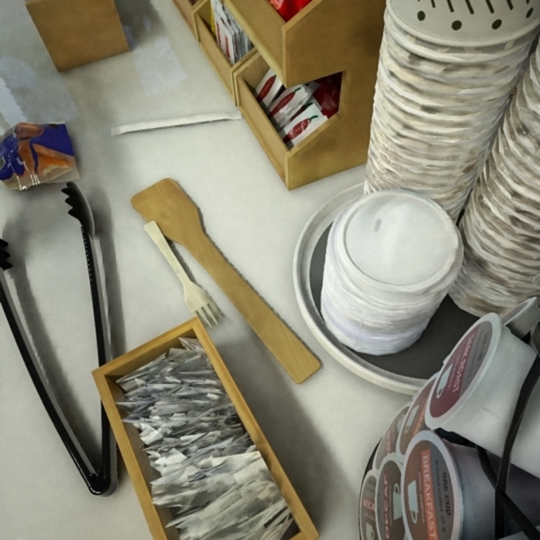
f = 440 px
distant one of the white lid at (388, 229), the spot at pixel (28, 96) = The spot at pixel (28, 96)
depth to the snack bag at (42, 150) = 0.523 m
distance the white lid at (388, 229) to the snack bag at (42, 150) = 0.424 m
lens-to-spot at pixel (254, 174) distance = 0.520 m
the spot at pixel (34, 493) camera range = 0.349 m
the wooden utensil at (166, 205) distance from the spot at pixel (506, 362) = 0.410 m
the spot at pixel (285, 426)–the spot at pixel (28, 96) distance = 0.583 m
